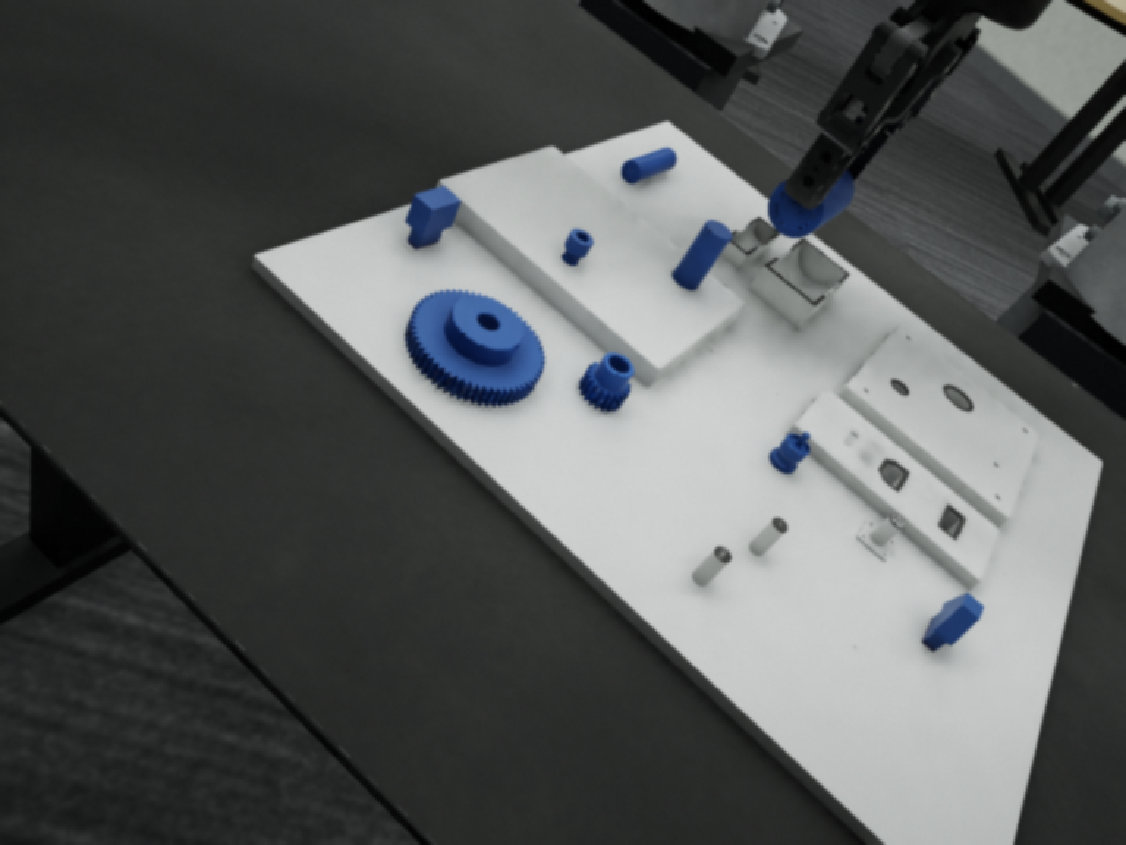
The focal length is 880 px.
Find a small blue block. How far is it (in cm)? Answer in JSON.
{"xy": [941, 631], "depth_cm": 38.4}
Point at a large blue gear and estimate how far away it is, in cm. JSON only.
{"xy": [496, 339], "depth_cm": 37.6}
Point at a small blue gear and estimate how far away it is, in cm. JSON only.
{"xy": [613, 368], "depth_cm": 40.9}
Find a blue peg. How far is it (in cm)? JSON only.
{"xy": [705, 238], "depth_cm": 46.3}
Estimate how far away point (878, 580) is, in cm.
40.9
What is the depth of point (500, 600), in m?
0.323
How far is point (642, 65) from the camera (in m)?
0.733
